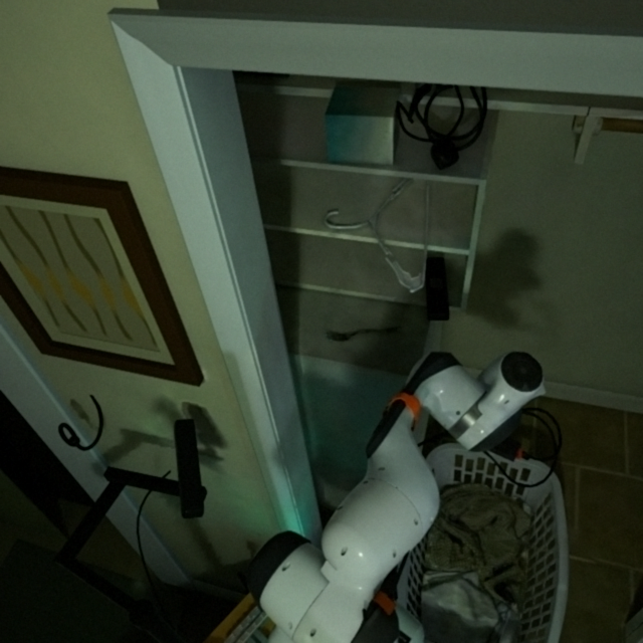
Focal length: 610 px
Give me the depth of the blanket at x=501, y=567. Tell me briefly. Roughly 1.76 metres.
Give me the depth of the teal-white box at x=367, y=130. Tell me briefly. Roughly 1.16 metres.
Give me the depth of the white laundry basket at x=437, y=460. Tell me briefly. Roughly 1.84 metres.
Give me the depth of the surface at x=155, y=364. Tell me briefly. Roughly 1.04 metres.
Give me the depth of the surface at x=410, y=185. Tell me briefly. Roughly 1.46 metres.
